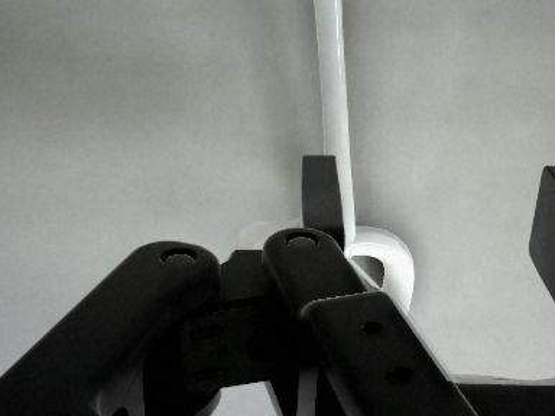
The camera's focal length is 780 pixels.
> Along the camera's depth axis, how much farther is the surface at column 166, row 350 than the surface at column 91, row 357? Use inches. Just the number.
0.9
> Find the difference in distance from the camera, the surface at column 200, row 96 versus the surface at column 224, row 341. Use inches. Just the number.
5.1
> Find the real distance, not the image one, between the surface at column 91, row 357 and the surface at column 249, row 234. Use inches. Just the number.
1.8
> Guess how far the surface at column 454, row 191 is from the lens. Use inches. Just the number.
10.3
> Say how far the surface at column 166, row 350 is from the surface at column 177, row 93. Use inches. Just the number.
5.6
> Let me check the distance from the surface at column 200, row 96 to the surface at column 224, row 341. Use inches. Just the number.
5.6
